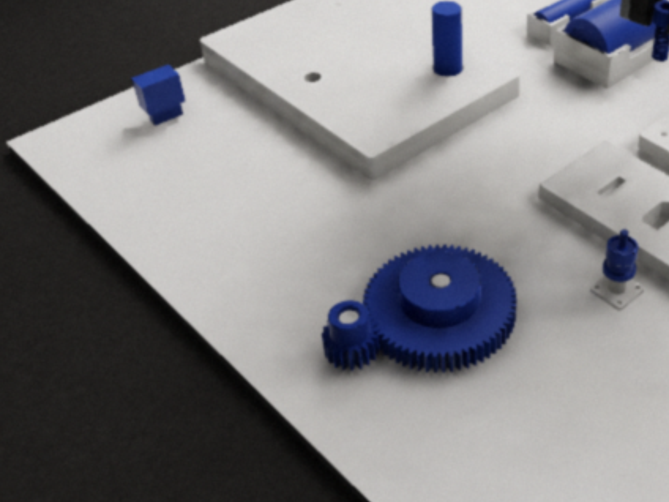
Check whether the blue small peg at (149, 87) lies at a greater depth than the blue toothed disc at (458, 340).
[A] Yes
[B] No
[A]
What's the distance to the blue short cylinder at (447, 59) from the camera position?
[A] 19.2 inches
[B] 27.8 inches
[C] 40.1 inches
[A]
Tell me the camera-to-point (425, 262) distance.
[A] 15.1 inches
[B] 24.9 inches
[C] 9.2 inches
[A]
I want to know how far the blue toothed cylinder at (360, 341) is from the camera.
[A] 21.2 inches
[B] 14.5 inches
[B]
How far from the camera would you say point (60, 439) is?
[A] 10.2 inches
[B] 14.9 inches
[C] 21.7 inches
[B]
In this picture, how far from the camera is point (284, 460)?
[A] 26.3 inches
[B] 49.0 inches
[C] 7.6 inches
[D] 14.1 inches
[D]
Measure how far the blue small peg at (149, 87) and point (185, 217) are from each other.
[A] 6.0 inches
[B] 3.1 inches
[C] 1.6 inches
[B]
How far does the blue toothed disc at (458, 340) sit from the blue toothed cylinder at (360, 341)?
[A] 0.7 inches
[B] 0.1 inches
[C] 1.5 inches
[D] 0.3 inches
[C]
